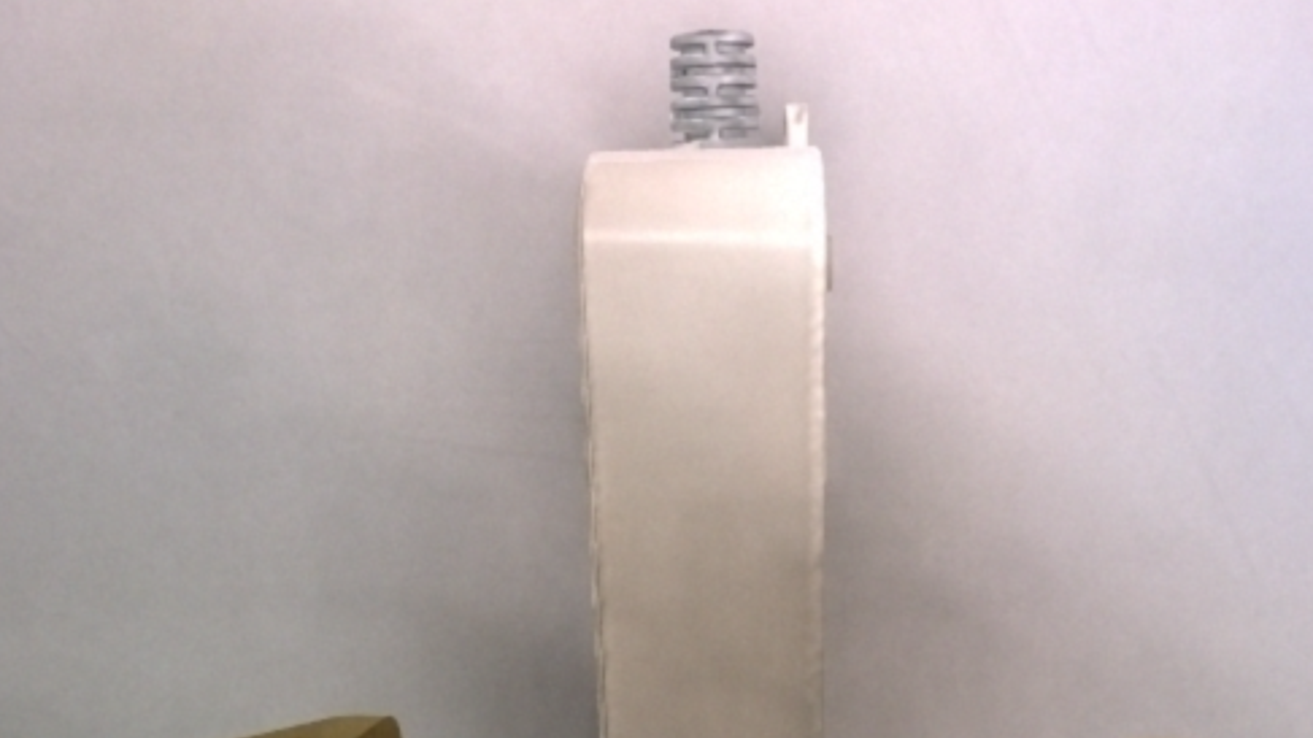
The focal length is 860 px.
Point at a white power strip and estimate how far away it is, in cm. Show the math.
Pixel: (719, 487)
Endpoints: (586, 474), (826, 474)
Size in pixels = 826 - 586 = 240 px
True size ≈ 2.7 cm
Distance = focal length · true size / size in pixels = 860 · 2.7 / 240 = 9.7 cm
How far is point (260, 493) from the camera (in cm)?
17.4
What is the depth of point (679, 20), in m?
0.153
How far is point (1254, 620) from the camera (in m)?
0.172
